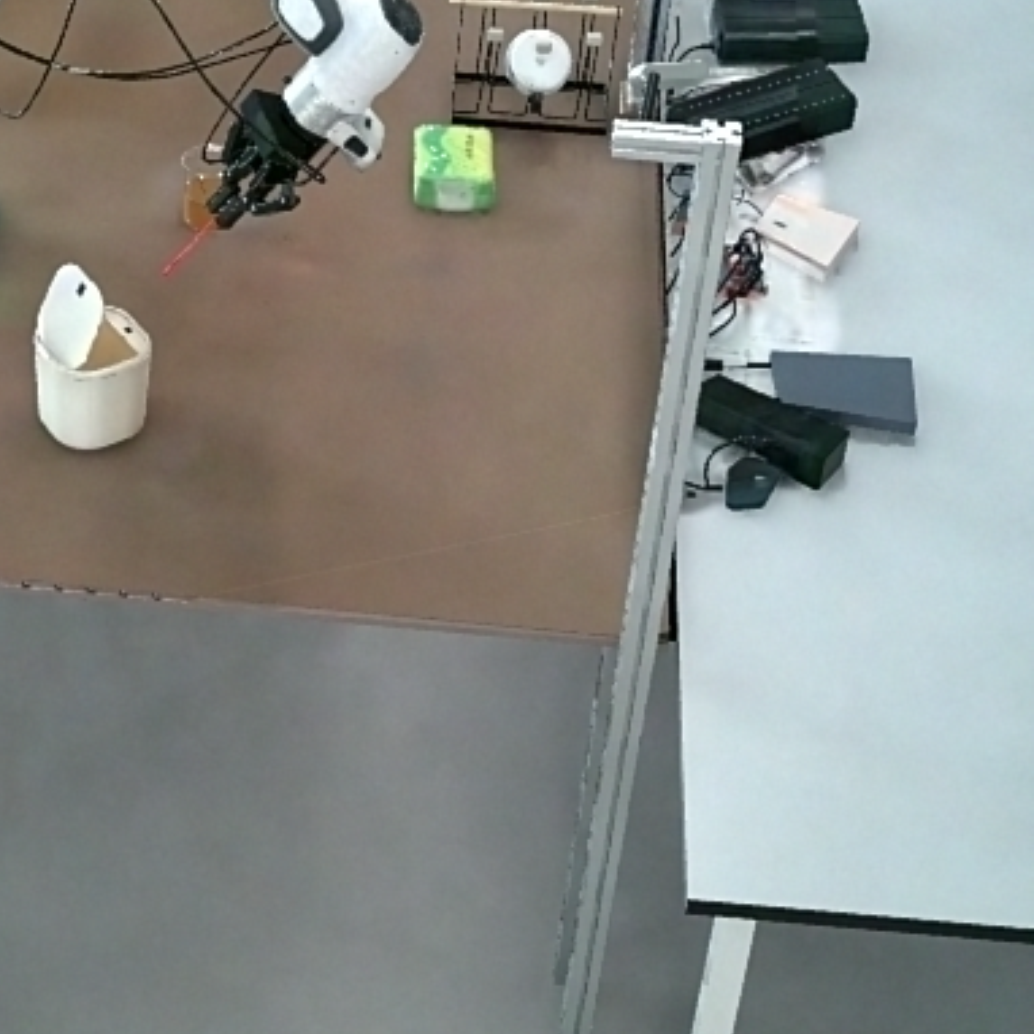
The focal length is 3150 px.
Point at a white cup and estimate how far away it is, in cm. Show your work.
Position in the image: (526, 66)
Edges: (512, 86), (568, 47)
Span in the image = √((568 − 512)² + (86 − 47)²) = 68 px
Actual span ≈ 9.9 cm
Depth = focal length × actual span / span in the image = 3150 × 9.9 / 68 = 458.6 cm
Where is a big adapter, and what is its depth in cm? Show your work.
Position in the image: (813, 437)
Edges: (755, 457), (782, 403)
Span in the image = √((782 − 755)² + (457 − 403)²) = 60 px
Actual span ≈ 7.9 cm
Depth = focal length × actual span / span in the image = 3150 × 7.9 / 60 = 414.8 cm
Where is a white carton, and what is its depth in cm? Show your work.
Position in the image: (824, 236)
Edges: (766, 213), (846, 254)
Span in the image = √((846 − 766)² + (254 − 213)²) = 90 px
Actual span ≈ 12.6 cm
Depth = focal length × actual span / span in the image = 3150 × 12.6 / 90 = 441.0 cm
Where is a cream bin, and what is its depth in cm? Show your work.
Position in the image: (101, 396)
Edges: (35, 357), (150, 357)
Span in the image = 150 − 35 = 115 px
Actual span ≈ 14.4 cm
Depth = focal length × actual span / span in the image = 3150 × 14.4 / 115 = 394.4 cm
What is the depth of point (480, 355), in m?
4.177
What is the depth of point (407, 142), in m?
4.561
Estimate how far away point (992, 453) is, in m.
4.079
